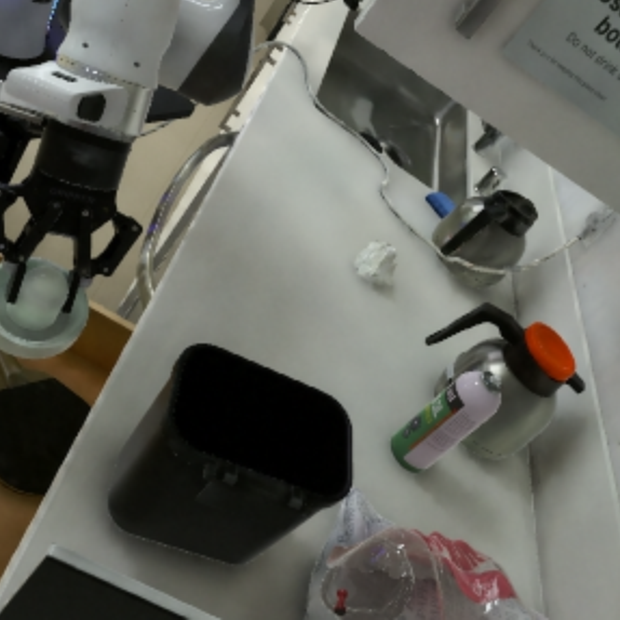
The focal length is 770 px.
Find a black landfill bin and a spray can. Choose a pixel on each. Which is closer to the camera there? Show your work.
Black landfill bin: at (251, 426), depth ~ 80.4 cm
Spray can: at (446, 422), depth ~ 97.7 cm
Comparison: 80.4 < 97.7
Closer to the camera: black landfill bin
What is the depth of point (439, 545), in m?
0.821
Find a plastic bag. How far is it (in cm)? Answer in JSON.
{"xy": [376, 564], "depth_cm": 72.8}
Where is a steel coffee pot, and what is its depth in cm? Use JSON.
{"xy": [508, 437], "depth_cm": 110.9}
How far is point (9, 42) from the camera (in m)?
1.169
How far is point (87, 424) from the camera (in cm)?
79.3
